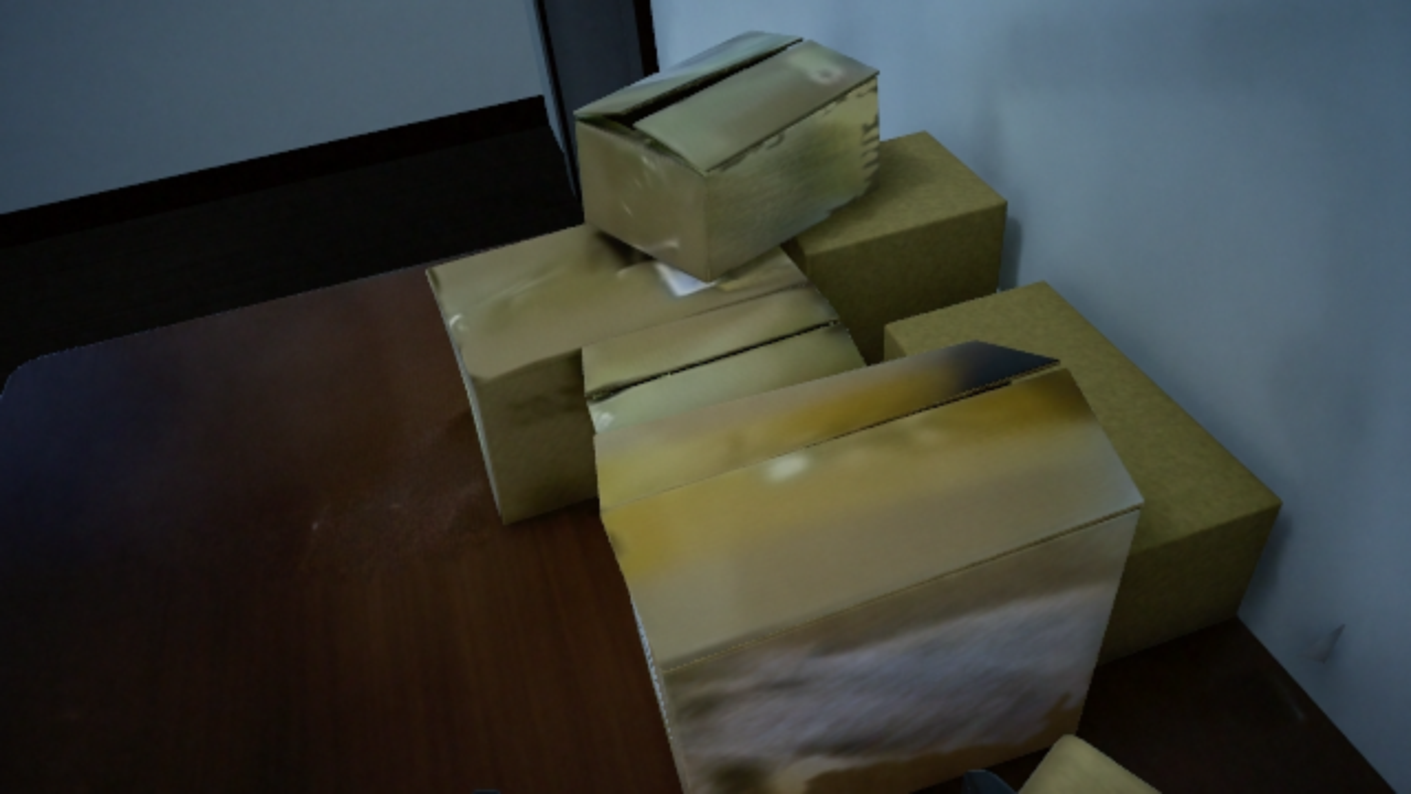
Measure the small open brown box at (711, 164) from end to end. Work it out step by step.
True size ≈ 15.1 cm
Opposite edges: (587, 222), (877, 88)
Size in pixels = √((877 - 587)² + (222 - 88)²) = 319 px
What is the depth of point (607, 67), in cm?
146.0
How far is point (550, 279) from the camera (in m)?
0.466
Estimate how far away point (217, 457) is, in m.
0.535
